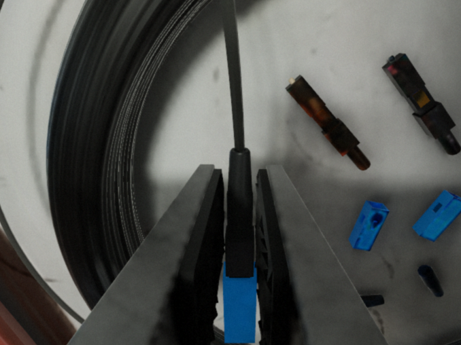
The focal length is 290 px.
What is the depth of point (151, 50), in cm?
9.4
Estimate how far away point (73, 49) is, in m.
0.090
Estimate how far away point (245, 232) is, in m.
0.076
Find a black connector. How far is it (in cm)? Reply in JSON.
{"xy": [234, 232], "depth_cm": 7.5}
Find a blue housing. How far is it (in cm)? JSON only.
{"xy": [370, 233], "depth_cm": 15.3}
